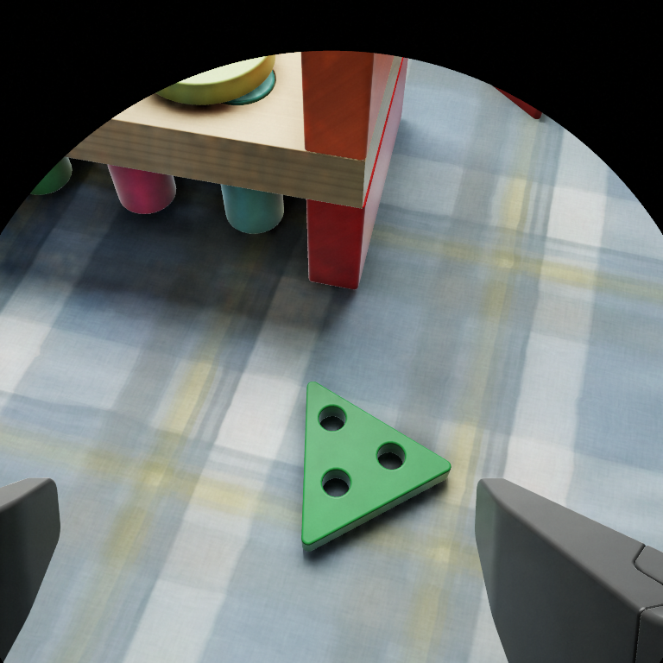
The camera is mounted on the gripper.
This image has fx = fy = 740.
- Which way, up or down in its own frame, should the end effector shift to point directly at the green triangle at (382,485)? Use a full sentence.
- For pointing at the green triangle at (382,485), the required vertical shift in the gripper frame is down.
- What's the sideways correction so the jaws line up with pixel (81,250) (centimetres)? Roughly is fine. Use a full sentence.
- The horizontal offset in the image from the tool tip to pixel (81,250) is 8 centimetres to the left.
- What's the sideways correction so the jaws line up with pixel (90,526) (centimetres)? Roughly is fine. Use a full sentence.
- The horizontal offset in the image from the tool tip to pixel (90,526) is 6 centimetres to the left.
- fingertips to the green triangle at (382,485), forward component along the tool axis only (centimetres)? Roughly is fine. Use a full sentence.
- The fingertips would draw even with the green triangle at (382,485) after a forward move of 9 centimetres.
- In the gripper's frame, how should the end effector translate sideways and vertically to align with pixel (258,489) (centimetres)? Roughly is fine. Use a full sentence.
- Aligning the claw with pixel (258,489) in gripper coordinates takes 1 centimetre to the left and 4 centimetres down.
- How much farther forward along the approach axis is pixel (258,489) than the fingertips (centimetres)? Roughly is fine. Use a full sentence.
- Along where the gripper points, the separation between its tips and pixel (258,489) is 10 centimetres.
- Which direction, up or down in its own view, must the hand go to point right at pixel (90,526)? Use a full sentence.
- From the wrist cam's viewpoint, getting the tool on pixel (90,526) means going down.
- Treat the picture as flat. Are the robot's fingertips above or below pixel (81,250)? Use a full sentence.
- The robot's fingertips appear below pixel (81,250) in the picture.
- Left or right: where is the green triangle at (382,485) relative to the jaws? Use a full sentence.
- With the gripper as reference, the green triangle at (382,485) sits to the right.
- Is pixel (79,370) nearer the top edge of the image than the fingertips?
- Yes.
